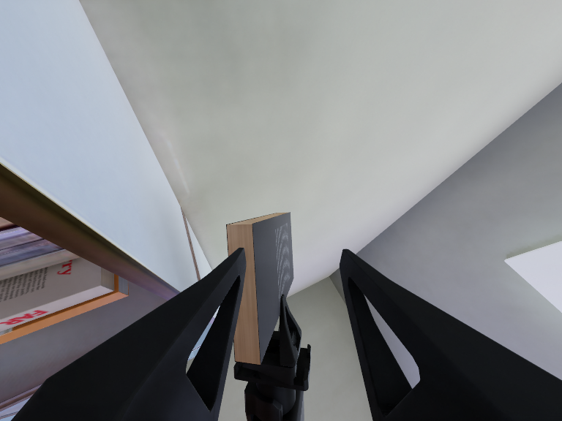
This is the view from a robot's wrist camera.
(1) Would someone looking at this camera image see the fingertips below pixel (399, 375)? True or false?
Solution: False
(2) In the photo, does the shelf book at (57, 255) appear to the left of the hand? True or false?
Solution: True
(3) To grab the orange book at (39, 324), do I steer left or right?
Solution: Left
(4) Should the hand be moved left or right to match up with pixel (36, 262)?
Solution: Left
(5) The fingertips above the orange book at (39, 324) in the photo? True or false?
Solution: True
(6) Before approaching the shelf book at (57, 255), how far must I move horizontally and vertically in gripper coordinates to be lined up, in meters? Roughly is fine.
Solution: Left by 0.25m and down by 0.07m
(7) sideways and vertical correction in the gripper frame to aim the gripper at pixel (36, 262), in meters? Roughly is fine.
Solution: Left by 0.27m and down by 0.07m
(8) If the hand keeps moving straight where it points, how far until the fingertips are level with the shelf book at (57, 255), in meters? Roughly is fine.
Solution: 0.06m
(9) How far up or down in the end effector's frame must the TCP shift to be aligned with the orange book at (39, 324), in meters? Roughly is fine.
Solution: Down by 0.14m
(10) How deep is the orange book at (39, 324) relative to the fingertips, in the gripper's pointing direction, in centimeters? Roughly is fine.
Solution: 3cm
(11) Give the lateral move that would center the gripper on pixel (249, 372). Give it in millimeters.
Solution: Left by 51mm
